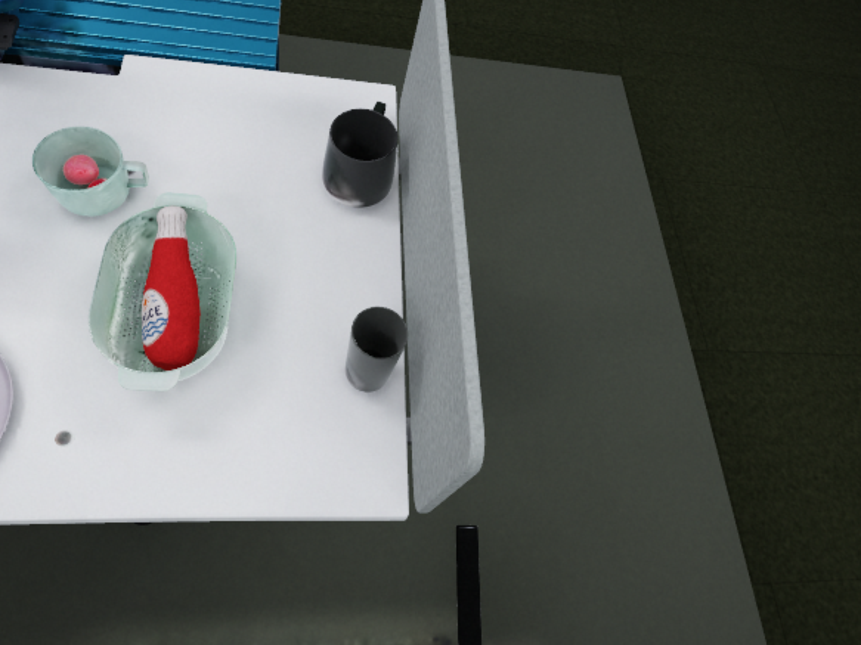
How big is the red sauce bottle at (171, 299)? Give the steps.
Real span ~ 23.1 cm
Edge pixels: (171, 205), (171, 367)
Span in pixels = 367 - 205 = 162 px
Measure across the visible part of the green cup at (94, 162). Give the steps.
Real span ~ 12.7 cm
Edge pixels: (56, 200), (116, 141)
Span in pixels = sqrt((116 - 56)**2 + (200 - 141)**2) = 84 px
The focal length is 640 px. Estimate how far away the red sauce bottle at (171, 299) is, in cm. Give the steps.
Depth = focal length * real span / span in pixels = 640 * 23.1 / 162 = 91.3 cm
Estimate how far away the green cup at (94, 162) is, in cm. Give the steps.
Depth = focal length * real span / span in pixels = 640 * 12.7 / 84 = 96.8 cm
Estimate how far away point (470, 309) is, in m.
0.712
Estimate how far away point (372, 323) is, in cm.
92.4
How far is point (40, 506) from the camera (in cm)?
82.3
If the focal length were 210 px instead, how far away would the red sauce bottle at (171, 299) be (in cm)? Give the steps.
Depth = focal length * real span / span in pixels = 210 * 23.1 / 162 = 29.9 cm
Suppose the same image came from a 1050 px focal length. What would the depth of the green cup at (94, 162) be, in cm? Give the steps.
Depth = focal length * real span / span in pixels = 1050 * 12.7 / 84 = 158.8 cm
